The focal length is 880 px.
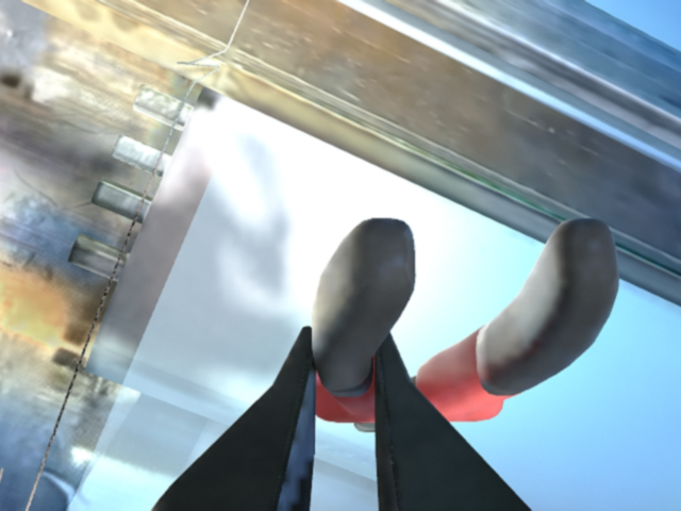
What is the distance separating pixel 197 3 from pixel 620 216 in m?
0.283

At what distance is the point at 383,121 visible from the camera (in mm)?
508

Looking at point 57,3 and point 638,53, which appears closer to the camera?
point 57,3

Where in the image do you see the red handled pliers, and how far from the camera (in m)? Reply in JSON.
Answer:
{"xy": [555, 297], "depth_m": 0.127}

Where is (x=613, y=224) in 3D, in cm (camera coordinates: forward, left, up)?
(53.7, -16.8, 1.9)

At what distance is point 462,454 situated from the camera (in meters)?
0.150

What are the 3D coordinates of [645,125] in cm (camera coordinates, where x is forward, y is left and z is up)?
(60.4, -21.1, 9.0)

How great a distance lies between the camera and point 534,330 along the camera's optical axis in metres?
0.147

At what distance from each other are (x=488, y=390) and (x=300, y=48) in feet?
1.145

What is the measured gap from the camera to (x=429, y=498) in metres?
0.138

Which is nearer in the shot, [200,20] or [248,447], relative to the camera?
[248,447]

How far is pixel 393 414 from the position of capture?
6.40 inches

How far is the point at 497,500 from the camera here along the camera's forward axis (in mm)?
137

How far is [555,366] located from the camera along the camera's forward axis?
0.528 feet

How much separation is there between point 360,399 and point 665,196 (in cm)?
41.6

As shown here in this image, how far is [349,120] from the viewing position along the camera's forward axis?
502 mm

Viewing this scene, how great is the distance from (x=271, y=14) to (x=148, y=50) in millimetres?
73

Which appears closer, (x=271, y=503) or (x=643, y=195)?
(x=271, y=503)
